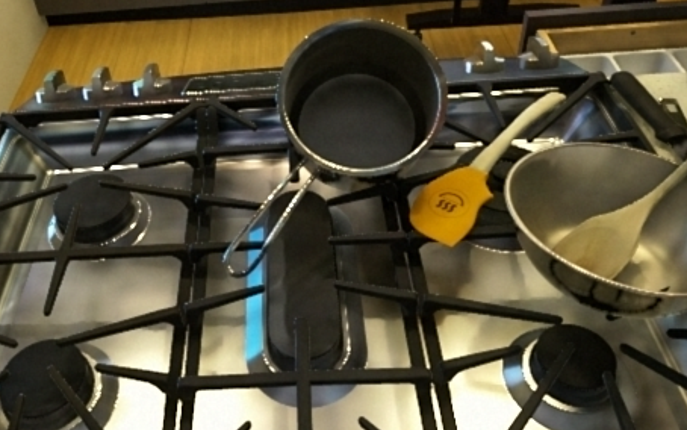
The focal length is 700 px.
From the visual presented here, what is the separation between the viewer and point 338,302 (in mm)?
710

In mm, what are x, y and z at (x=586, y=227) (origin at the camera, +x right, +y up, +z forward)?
(211, -9, 659)

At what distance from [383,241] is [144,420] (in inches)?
11.05

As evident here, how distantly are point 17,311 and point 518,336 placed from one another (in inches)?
20.36

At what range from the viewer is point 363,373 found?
1.944ft

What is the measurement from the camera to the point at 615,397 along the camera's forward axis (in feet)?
1.91

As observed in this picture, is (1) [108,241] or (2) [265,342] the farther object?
(1) [108,241]

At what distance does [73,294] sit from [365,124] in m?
0.38

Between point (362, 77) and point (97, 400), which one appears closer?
point (97, 400)

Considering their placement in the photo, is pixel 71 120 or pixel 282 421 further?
pixel 71 120

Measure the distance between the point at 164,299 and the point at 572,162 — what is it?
434 millimetres

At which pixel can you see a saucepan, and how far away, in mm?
[380,91], 805 mm

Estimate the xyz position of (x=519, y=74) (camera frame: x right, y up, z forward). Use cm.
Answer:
(22.0, 18.2, 91.8)

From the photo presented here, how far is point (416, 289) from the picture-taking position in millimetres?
689

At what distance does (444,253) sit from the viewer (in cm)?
78.5

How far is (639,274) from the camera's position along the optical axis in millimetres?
671

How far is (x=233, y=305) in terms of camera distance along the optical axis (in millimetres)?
735

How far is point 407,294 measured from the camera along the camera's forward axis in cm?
64.9
